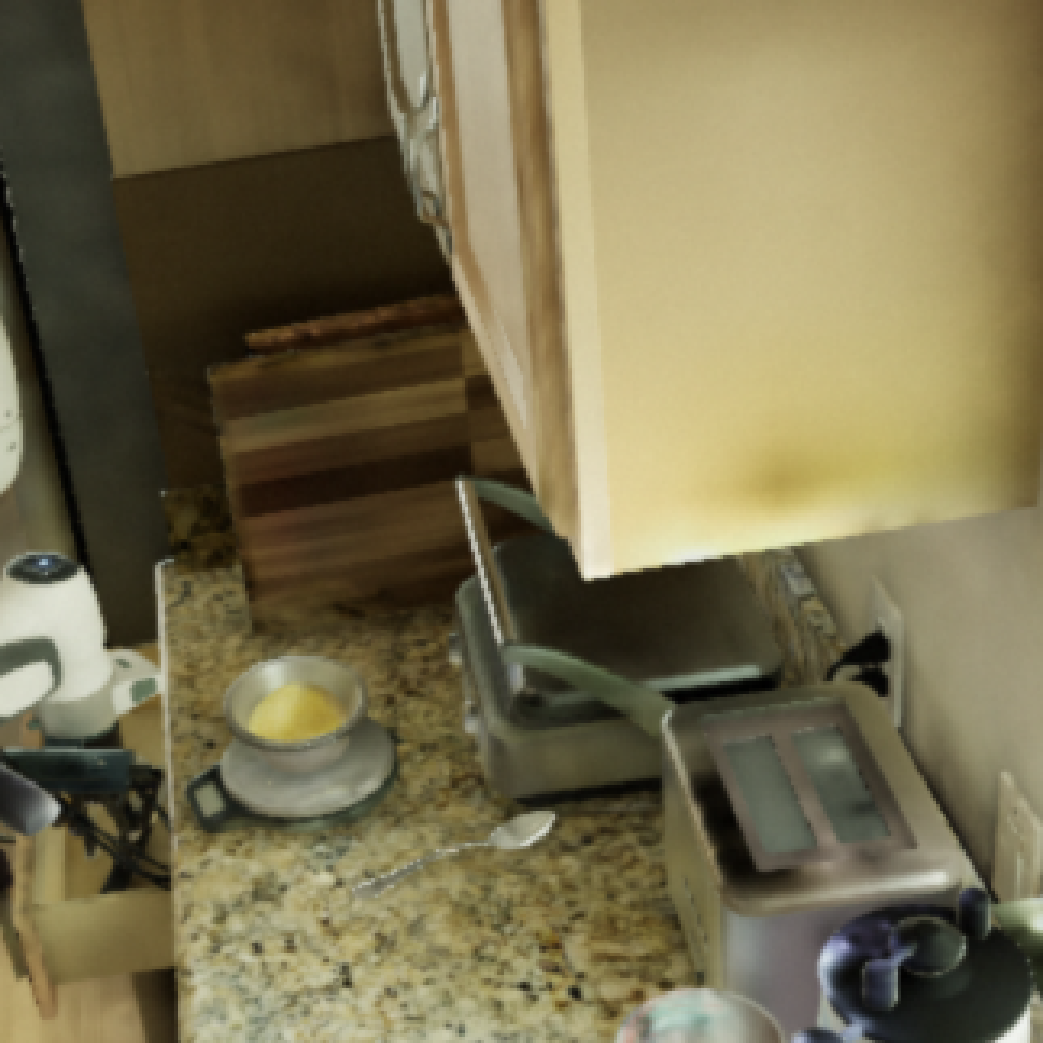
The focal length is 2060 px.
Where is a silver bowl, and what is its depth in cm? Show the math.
Pixel: (250, 682)
Edge pixels: (226, 700), (367, 700)
Apparent size = 367 - 226 = 141 px
Physical size ≈ 13.5 cm
Distance = focal length × physical size / apparent size = 2060 × 13.5 / 141 = 197.2 cm
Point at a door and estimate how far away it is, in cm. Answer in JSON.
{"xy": [485, 172], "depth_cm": 144.6}
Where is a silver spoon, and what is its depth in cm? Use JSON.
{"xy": [537, 821], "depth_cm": 187.1}
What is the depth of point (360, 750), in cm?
196.7
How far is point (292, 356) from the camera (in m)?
2.039
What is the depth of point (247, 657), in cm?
217.8
